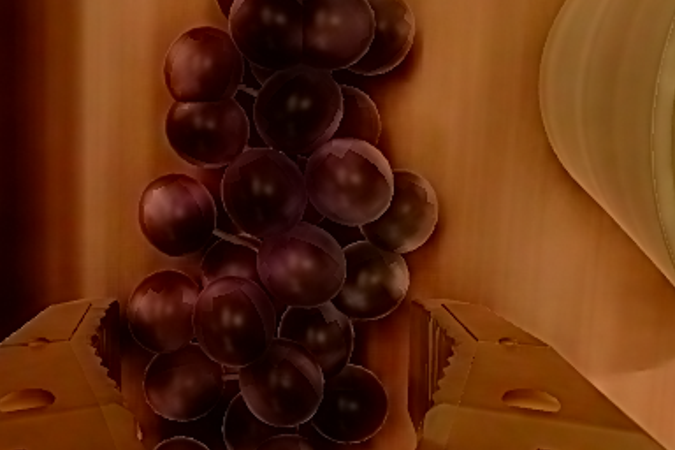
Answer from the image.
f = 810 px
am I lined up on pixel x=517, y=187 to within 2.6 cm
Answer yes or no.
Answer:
No.
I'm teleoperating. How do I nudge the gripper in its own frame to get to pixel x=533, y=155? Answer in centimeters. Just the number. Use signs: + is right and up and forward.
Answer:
[6, 4, 1]
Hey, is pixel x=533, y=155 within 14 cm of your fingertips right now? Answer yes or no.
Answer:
Yes.
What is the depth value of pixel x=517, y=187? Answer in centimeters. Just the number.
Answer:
18
